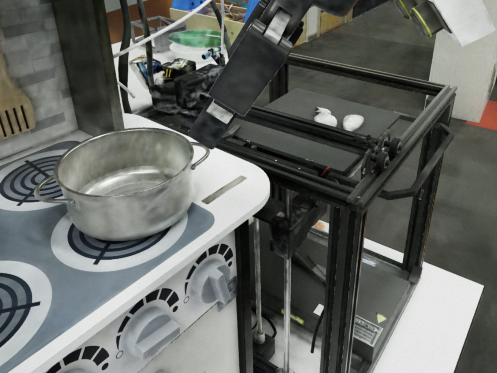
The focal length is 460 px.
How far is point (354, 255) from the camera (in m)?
0.553
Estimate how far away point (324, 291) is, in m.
0.920
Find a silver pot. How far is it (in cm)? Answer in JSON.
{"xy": [124, 176], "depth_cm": 47.7}
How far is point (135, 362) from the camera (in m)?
0.386
